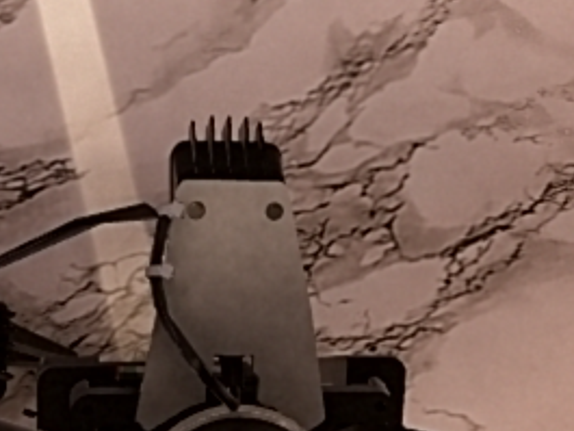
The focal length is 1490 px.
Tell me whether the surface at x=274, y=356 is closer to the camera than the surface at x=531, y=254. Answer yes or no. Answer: yes
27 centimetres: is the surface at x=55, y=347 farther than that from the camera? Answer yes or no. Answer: yes
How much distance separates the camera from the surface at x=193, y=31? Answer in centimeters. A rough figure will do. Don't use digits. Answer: sixty-eight centimetres
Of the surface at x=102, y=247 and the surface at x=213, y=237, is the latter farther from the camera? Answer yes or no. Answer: no
